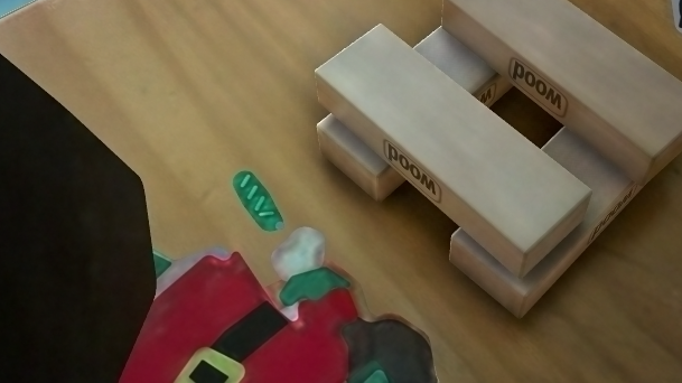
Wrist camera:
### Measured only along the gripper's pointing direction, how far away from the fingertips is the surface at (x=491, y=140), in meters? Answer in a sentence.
The surface at (x=491, y=140) is 0.130 m ahead.

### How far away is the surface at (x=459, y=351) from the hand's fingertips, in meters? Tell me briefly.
About 0.148 m straight-line.

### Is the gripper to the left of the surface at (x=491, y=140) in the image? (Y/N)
Y

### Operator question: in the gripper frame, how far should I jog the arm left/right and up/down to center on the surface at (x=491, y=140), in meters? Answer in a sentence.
Move the gripper 0.020 m to the right and 0.051 m down.

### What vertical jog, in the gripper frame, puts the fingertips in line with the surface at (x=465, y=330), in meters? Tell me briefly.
Around 0.096 m down, I think.

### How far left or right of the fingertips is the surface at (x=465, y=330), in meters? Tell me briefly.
Just about 0.013 m to the right.

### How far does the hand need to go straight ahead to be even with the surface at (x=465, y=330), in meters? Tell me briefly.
Around 0.113 m to go.

